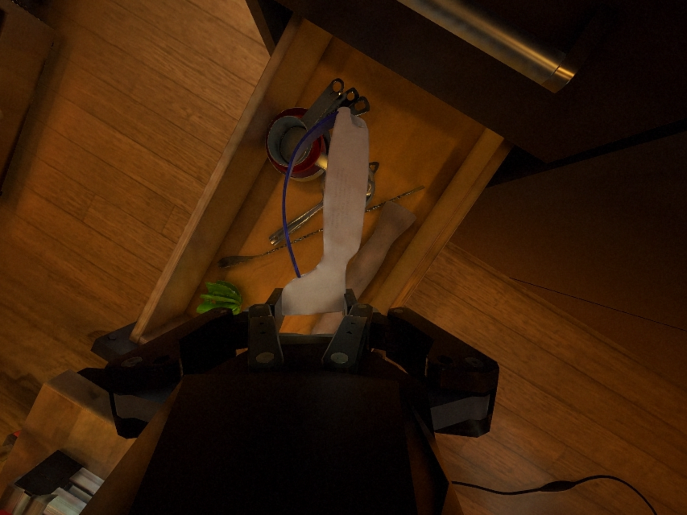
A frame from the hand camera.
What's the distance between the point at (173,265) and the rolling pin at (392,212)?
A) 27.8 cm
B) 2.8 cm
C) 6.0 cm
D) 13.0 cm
A)
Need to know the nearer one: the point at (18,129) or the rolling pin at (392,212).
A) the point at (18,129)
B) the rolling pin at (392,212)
B)
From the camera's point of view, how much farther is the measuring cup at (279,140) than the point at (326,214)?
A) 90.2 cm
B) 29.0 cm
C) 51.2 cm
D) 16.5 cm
D)
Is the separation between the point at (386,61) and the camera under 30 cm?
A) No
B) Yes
B)
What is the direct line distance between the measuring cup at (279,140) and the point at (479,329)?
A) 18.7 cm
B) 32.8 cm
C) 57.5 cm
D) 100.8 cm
D)
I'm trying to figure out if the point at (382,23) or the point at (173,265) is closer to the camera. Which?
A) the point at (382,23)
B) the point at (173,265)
A)
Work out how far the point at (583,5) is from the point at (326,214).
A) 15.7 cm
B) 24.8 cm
A)
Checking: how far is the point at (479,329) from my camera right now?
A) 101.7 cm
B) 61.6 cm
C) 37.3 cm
A)
